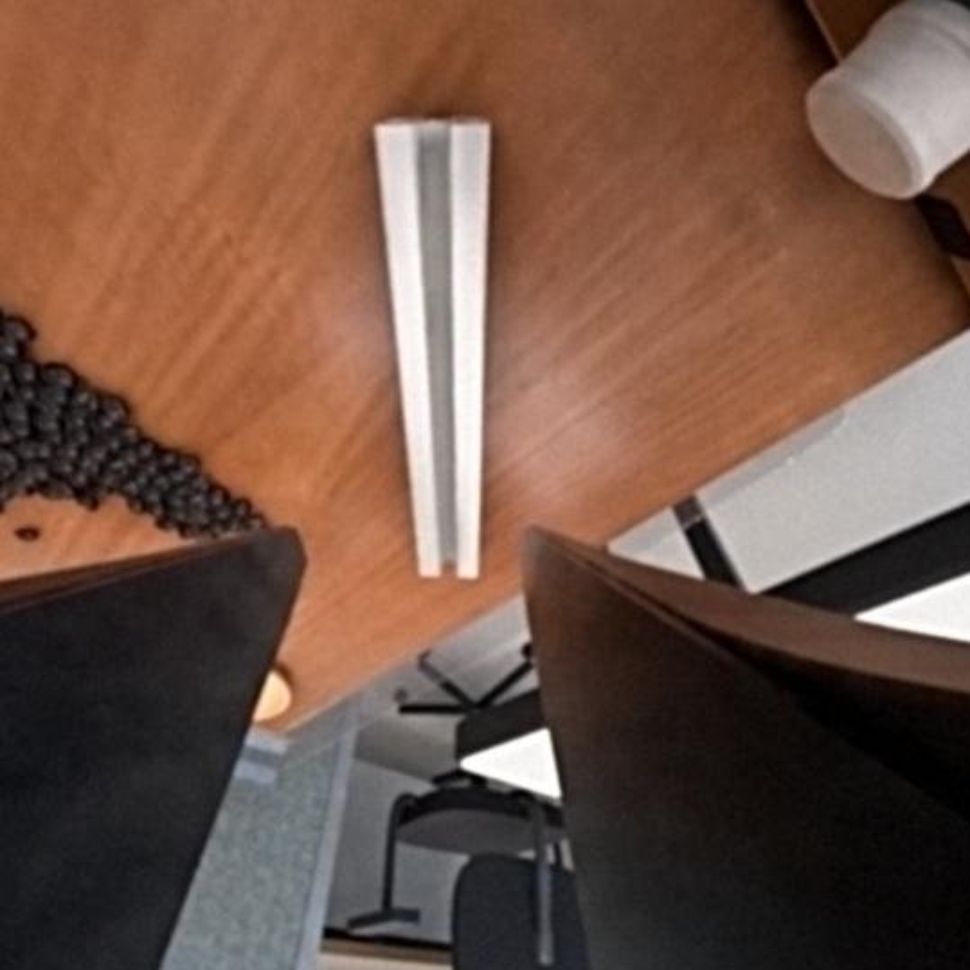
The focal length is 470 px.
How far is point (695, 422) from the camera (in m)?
0.15
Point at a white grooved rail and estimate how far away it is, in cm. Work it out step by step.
Location: (438, 416)
Opposite edges: (431, 120), (431, 575)
Size in pixels = 575 - 120 = 455 px
Actual size ~ 13.0 cm
Depth = focal length * actual size / size in pixels = 470 * 13.0 / 455 = 13.4 cm
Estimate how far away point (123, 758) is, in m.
0.05
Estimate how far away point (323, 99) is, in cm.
9.9
